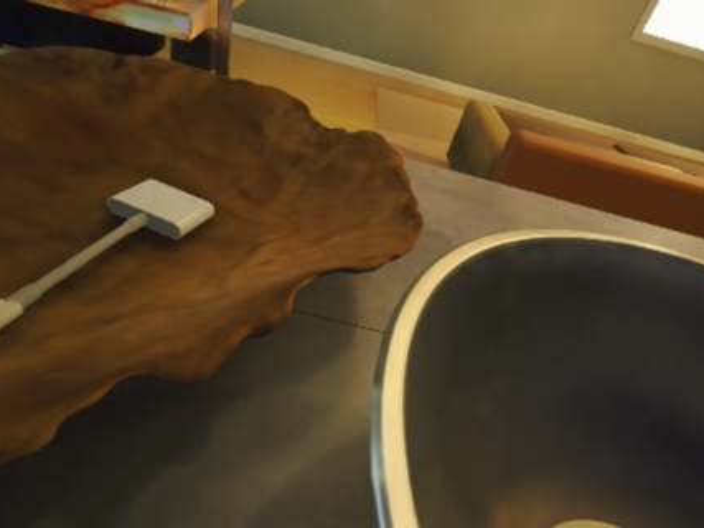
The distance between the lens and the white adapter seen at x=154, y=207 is 211 mm.
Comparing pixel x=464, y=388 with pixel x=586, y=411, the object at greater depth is pixel x=586, y=411.
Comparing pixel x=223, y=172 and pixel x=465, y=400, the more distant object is pixel x=223, y=172.
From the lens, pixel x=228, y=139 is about 261 mm away.
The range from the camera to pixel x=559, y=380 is 174 mm.
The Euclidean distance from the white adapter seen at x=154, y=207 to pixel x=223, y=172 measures 50 mm.
